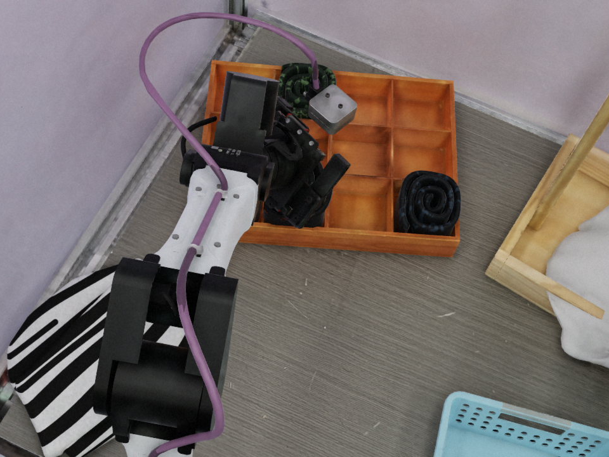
**Is the light blue plastic basket at (x=483, y=445) less than 50 centimetres out from the lens? (Y/N)**
N

**Depth estimate for the wooden clothes rack at (x=519, y=261), please. [cm] Round it. Spell it out.**
one hundred eleven centimetres

**Which one's further back, the point at (x=236, y=215) or the point at (x=463, y=274)?**
the point at (x=463, y=274)

**Is the point at (x=483, y=129) or is the point at (x=50, y=383) the farther one from the camera?**
the point at (x=483, y=129)

**If you measured straight from the light blue plastic basket at (x=483, y=445) to the wooden clothes rack at (x=519, y=261) with a ruler, what would you get? [cm] Round it. Spell it out.**
twenty-four centimetres

**The point at (x=252, y=110) or the point at (x=438, y=423), which one's closer?**
the point at (x=252, y=110)

**How far into the scene is the point at (x=536, y=332), counting from the camera? [cm] Round it. Spell it out.**
one hundred thirteen centimetres

**Using depth, how far is the point at (x=252, y=110) from the point at (x=463, y=274)? [cm] Round it. Spell it out.**
forty-two centimetres

